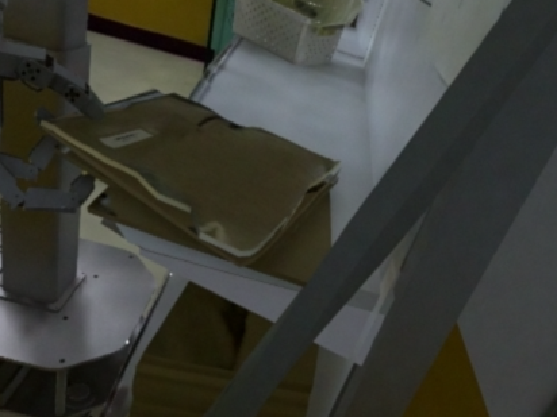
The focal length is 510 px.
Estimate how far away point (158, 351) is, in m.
0.55
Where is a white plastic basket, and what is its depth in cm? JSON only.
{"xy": [241, 30], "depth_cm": 112.0}
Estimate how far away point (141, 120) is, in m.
0.60
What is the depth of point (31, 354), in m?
1.16
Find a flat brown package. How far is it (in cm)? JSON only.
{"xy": [246, 172], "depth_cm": 55.2}
